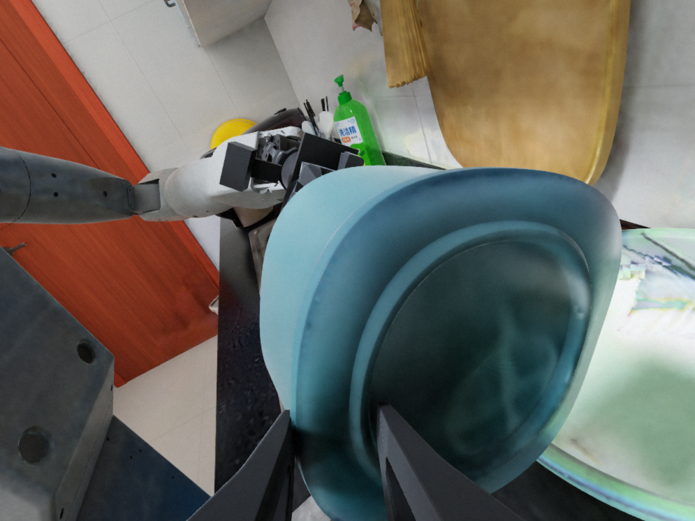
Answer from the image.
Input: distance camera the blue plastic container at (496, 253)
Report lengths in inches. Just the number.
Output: 4.3
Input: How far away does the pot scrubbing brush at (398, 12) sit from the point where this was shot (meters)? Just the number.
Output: 0.478
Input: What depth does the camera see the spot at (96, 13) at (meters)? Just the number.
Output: 1.322
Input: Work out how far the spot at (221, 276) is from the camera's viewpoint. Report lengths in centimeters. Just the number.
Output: 87.1
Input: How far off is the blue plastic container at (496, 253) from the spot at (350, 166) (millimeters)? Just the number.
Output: 270
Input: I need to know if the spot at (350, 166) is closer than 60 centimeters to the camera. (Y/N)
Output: Y.
